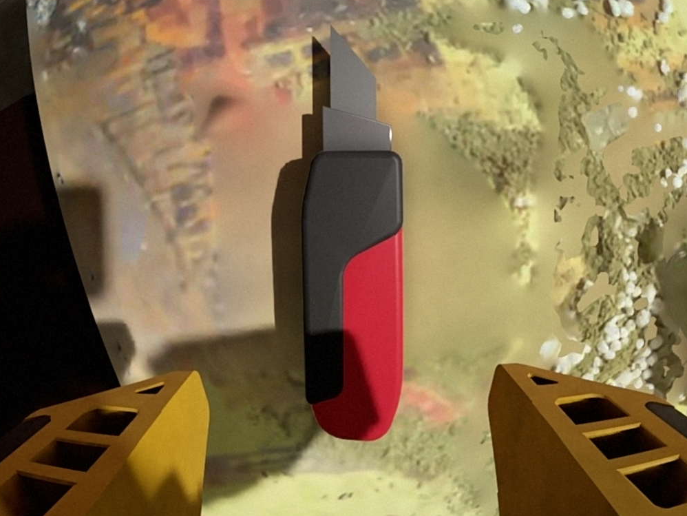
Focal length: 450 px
What's the distance to the red utility knife at (x=341, y=295) from the camera position?
Options: 207 millimeters | 137 millimeters
137 millimeters
What distance separates the spot at (x=470, y=202) from the camera?
Options: 274 millimeters | 147 millimeters | 511 millimeters | 953 millimeters
147 millimeters
What distance separates the spot at (x=217, y=295) from the camera?
Options: 79 millimeters | 219 millimeters | 156 millimeters | 111 millimeters
156 millimeters
what is distance of the spot at (x=347, y=64) to the camera
Options: 35 millimeters | 84 millimeters | 54 millimeters | 131 millimeters
131 millimeters
